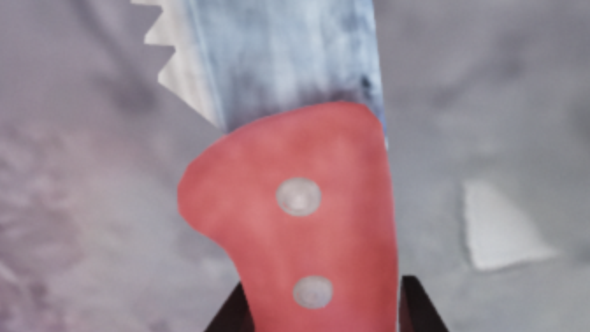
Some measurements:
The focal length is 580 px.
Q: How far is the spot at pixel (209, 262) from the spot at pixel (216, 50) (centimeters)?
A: My estimate is 12.1 centimeters.
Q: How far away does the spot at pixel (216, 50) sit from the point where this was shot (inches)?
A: About 3.8 inches from the camera.
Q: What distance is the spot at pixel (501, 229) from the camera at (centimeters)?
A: Somewhere near 18.7 centimeters.
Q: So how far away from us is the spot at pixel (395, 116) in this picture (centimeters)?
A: It's roughly 17.3 centimeters from the lens.
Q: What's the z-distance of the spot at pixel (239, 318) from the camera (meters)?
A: The spot at pixel (239, 318) sits about 0.111 meters away.
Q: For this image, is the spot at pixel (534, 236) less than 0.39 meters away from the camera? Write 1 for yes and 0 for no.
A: 1
